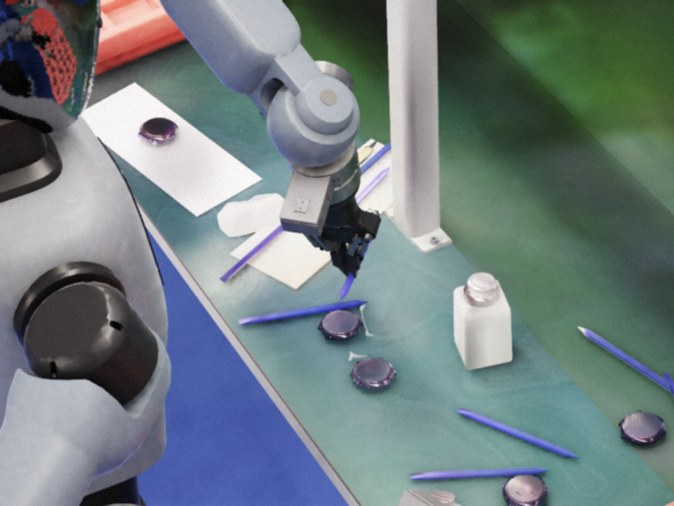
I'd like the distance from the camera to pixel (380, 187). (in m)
2.91
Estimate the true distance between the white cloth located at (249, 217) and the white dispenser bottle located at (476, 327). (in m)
0.38
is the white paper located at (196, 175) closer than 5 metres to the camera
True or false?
true
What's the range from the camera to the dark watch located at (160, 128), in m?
3.00
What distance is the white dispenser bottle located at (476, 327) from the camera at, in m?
2.62
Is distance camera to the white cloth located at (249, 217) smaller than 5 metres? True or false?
true
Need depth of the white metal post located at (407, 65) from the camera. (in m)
2.66
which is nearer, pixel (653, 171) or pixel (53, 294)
pixel (53, 294)
